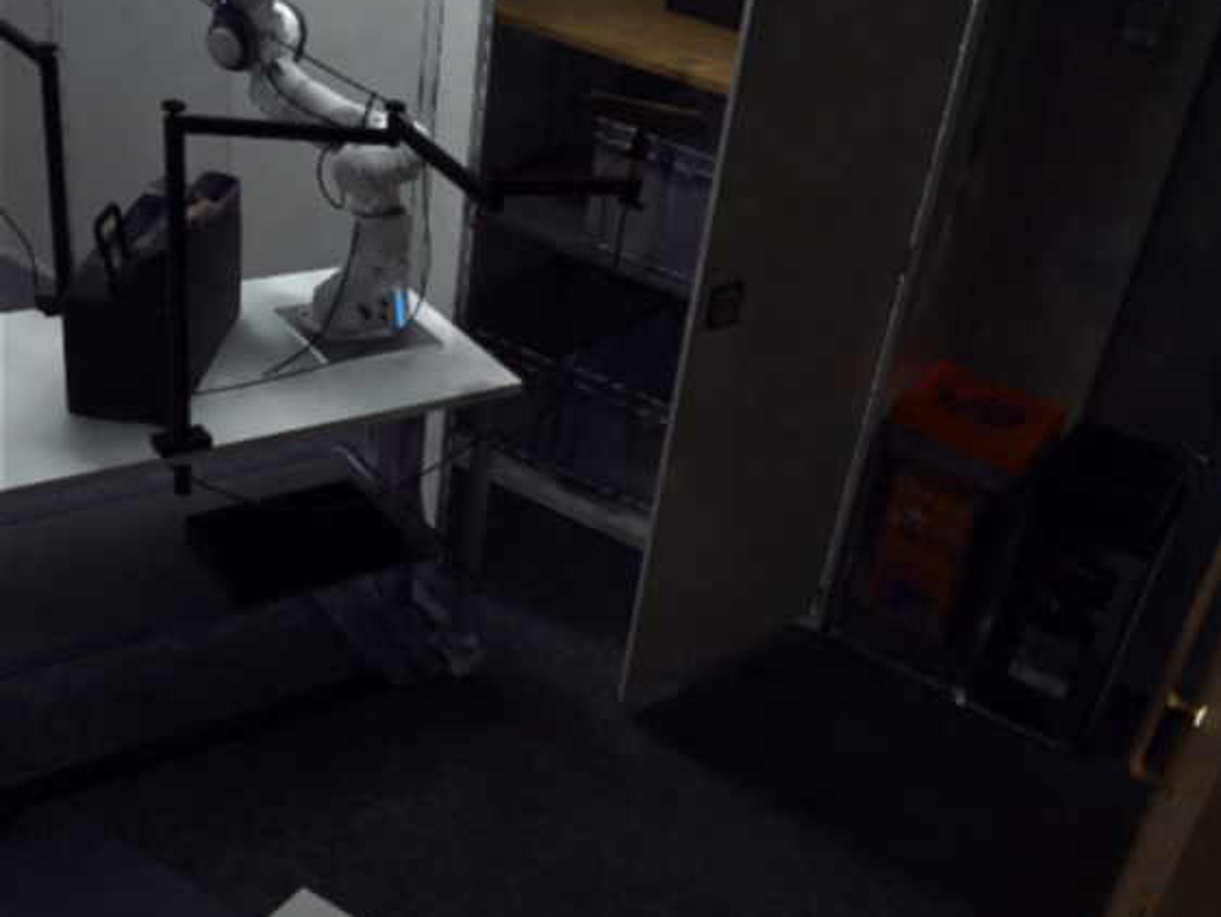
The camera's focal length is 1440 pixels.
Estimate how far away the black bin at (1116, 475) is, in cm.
301.5
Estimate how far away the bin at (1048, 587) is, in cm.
315.3
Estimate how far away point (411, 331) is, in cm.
291.0
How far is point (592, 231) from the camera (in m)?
3.528
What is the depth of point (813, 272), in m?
2.872
